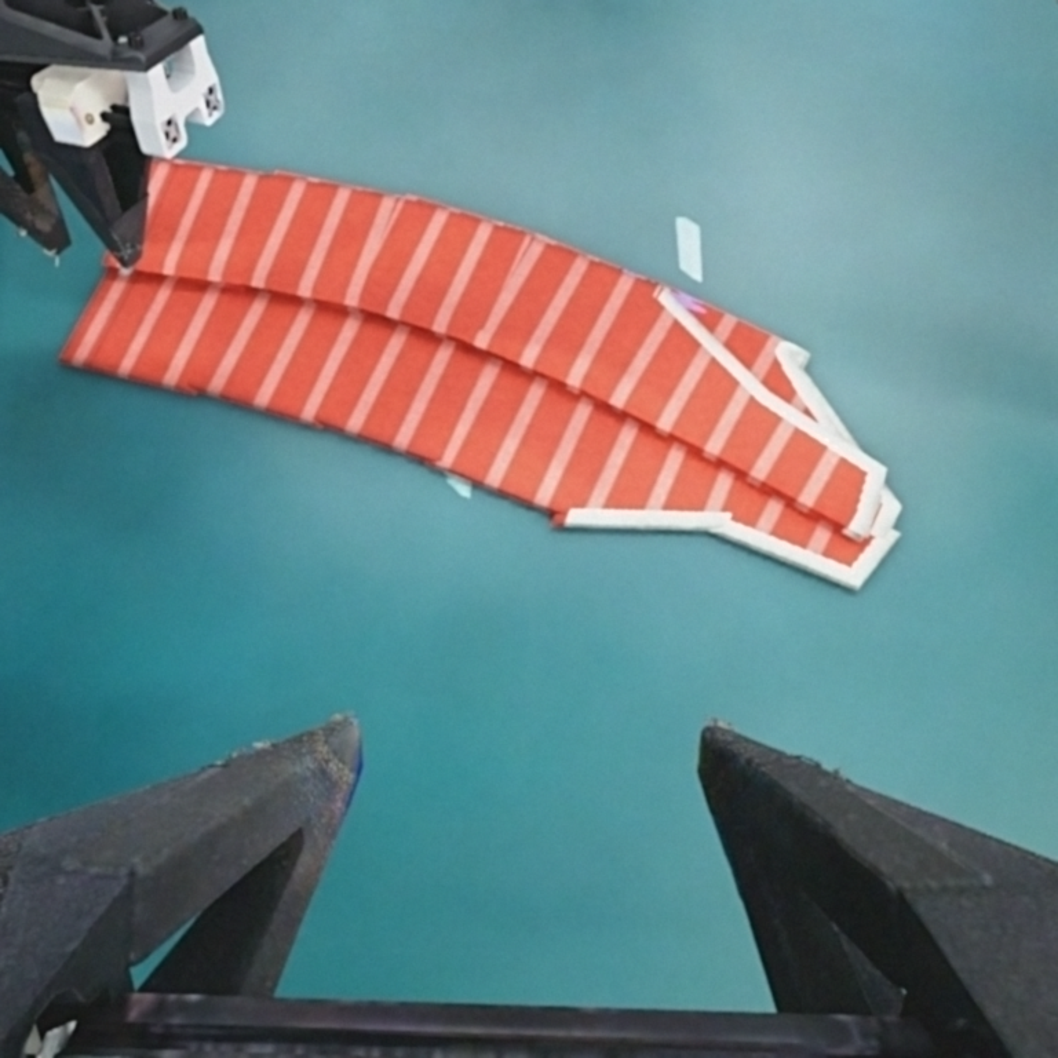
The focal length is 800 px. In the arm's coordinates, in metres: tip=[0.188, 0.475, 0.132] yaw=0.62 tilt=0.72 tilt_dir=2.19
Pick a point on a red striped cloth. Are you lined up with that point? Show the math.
Red striped cloth: at (382, 312)
Going straight down, the gripper lands at: (535, 787)
Gap right in the picture ≈ -0.084 m
Gap up in the picture ≈ 0.234 m
Picture right, in the arm's axes = (cos(yaw), sin(yaw)) = (cos(0.62), sin(0.62)) = (0.814, 0.581)
Picture up, in the arm's axes = (-sin(yaw), cos(yaw)) = (-0.581, 0.814)
Move = gap right · picture right + gap up · picture up = -0.084 · (0.814, 0.581) + 0.234 · (-0.581, 0.814) = (-0.204, 0.142) m
Target = tip + move = (0.188, 0.475) + (-0.204, 0.142) = (-0.016, 0.617) m
Distance to move = √((-0.204)² + 0.142²) = 0.249 m
Lined up (within 0.02 m)? 0.249 ≥ 0.02, so no
